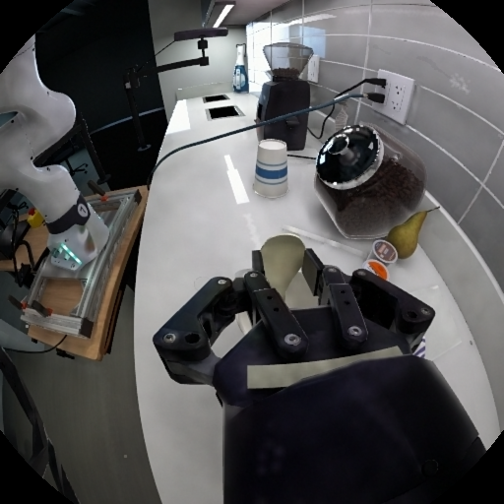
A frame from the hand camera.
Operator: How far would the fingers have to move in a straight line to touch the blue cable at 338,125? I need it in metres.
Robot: 0.431 metres
